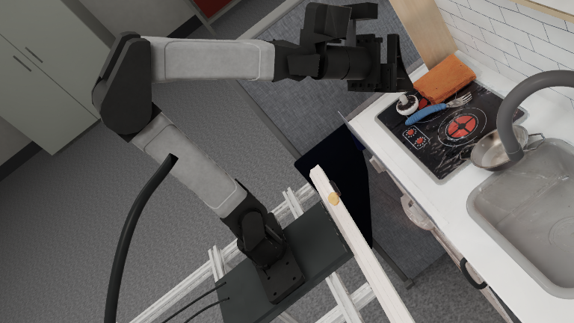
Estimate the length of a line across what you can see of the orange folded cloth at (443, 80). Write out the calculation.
Physical span ≈ 10.1 cm
Opposite edges: (423, 96), (465, 64)
Apparent span = sqrt((465 - 423)^2 + (96 - 64)^2) = 53 px
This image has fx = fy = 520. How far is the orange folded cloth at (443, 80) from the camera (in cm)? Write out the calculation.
Depth = focal length * physical span / apparent span = 520 * 10.1 / 53 = 99.1 cm
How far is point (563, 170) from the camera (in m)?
0.820
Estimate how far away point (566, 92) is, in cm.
78.7
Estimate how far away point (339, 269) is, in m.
1.743
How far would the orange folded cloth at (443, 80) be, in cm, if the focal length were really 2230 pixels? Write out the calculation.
Depth = focal length * physical span / apparent span = 2230 * 10.1 / 53 = 425.0 cm
